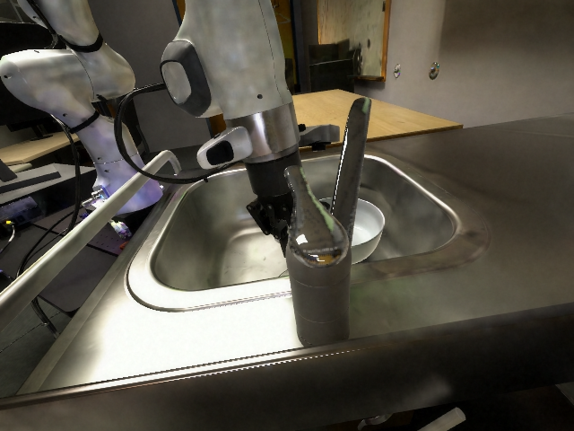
(1) How far away does pixel (x=486, y=379) sit from the point where this was shot?
(A) 11.2 cm (B) 16.4 cm
Solution: (B) 16.4 cm
(2) How far off is pixel (x=251, y=373) from whoever took this picture?
(A) 13.1 cm (B) 26.6 cm
Solution: (A) 13.1 cm
(3) How much farther away does pixel (x=7, y=315) sit than the tap at pixel (x=329, y=298)?
(A) 0.8 cm (B) 1.4 cm (C) 4.0 cm (D) 2.3 cm
Solution: (C) 4.0 cm
(4) dist pixel (x=251, y=373) to the tap at pixel (x=329, y=298)?
(A) 24.2 cm (B) 12.3 cm (C) 6.3 cm
Solution: (C) 6.3 cm
(5) For this image, determine the depth of pixel (x=391, y=171).
(A) 47.7 cm (B) 87.1 cm (C) 158.7 cm (D) 26.2 cm
Solution: (A) 47.7 cm
(6) Given pixel (x=195, y=358) and pixel (x=25, y=66), return the one farther from the camera.
(A) pixel (x=195, y=358) (B) pixel (x=25, y=66)
Solution: (B) pixel (x=25, y=66)
(7) Please report the distance between the lens and pixel (x=182, y=426).
(A) 15.4 cm (B) 31.7 cm
Solution: (A) 15.4 cm
